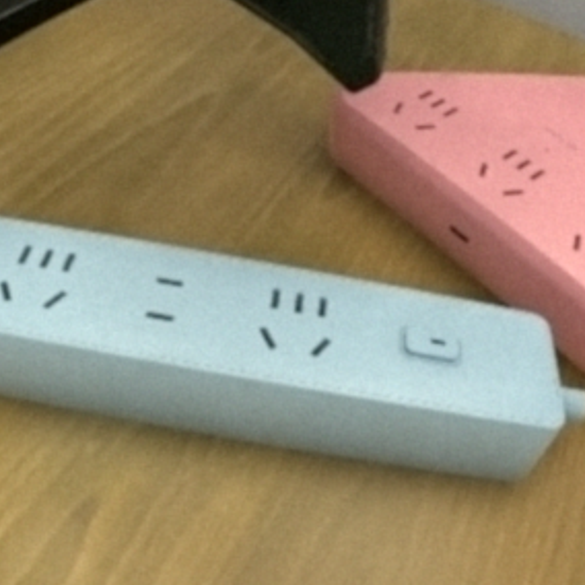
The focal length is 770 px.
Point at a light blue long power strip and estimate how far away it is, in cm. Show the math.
Position in the image: (347, 334)
Edge pixels: (238, 438), (269, 263)
Size in the image = √((269 - 238)² + (438 - 263)²) = 178 px
Physical size ≈ 4.8 cm
Depth = focal length · physical size / size in the image = 770 · 4.8 / 178 = 20.8 cm
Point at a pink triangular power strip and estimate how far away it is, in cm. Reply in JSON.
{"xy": [462, 145], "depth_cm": 26.2}
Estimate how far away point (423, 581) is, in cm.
18.8
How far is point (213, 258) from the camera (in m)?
0.210
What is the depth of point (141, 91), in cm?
31.4
